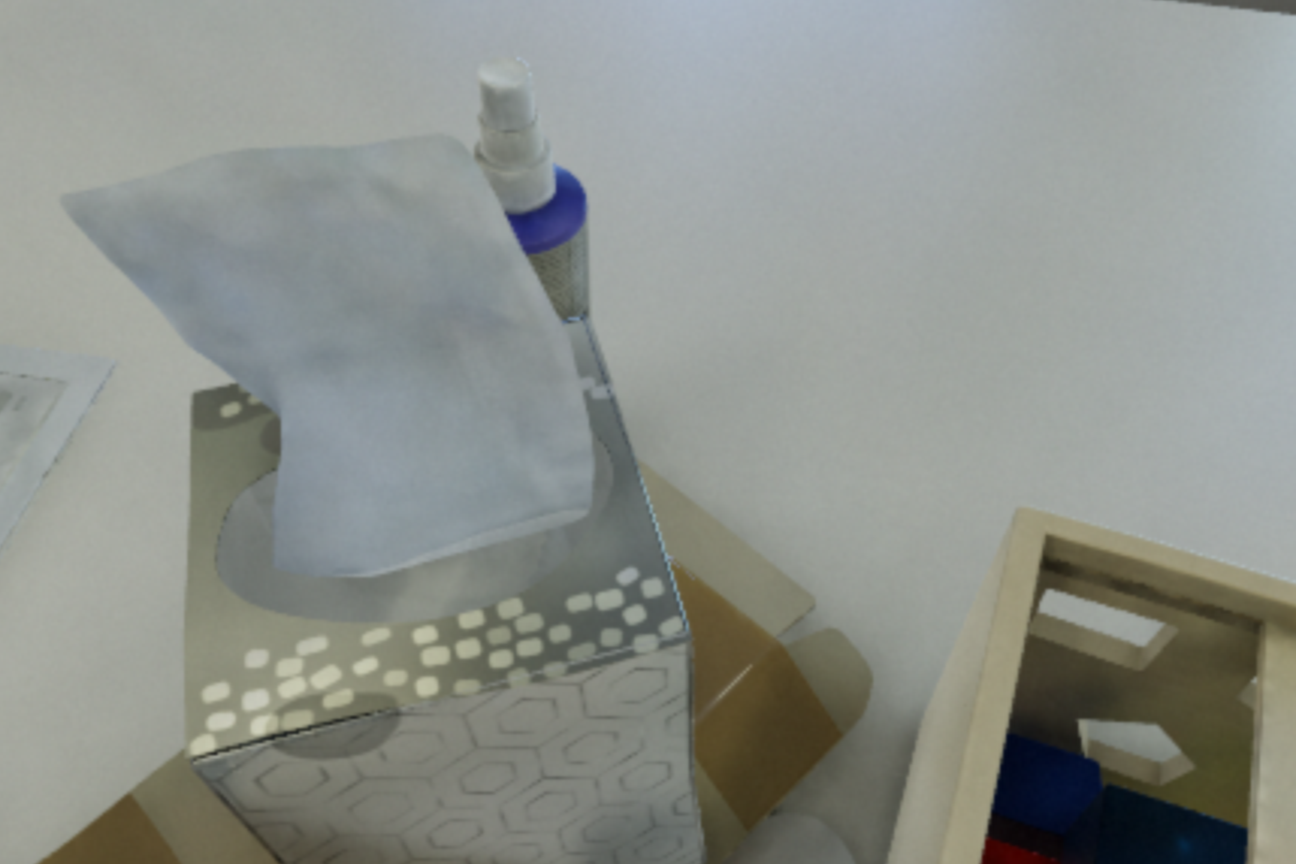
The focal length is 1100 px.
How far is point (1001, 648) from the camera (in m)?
0.29
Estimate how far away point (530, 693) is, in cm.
23.8
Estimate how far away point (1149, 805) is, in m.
0.33
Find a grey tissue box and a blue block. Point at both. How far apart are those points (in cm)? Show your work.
Grey tissue box: at (433, 805), depth: about 26.4 cm
Blue block: at (1143, 847), depth: about 32.2 cm
Difference across the image: about 19.7 cm
Depth difference = 32.2 - 26.4 = 5.8 cm
Distance = sqrt(difference across the image^2 + depth difference^2) = sqrt(19.7^2 + 5.8^2) = 20.5 cm
